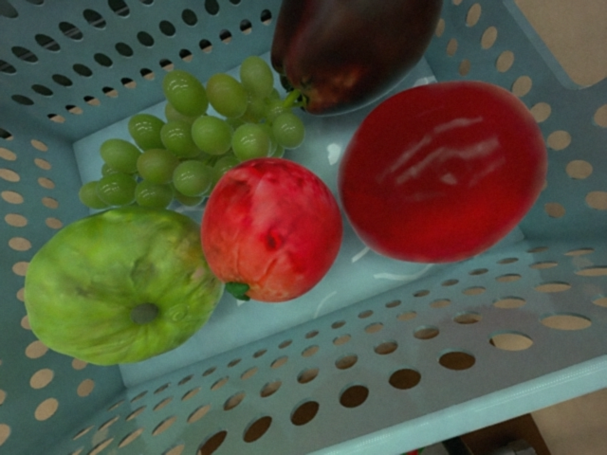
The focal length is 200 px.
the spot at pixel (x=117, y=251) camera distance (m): 0.074
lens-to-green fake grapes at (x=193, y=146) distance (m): 0.103
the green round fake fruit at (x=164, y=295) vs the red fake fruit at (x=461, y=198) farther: green round fake fruit
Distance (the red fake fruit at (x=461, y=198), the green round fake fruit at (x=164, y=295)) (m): 0.113
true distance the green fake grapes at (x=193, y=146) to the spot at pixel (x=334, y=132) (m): 0.088
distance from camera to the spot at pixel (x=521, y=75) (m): 0.092
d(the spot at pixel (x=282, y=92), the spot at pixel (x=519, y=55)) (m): 0.126
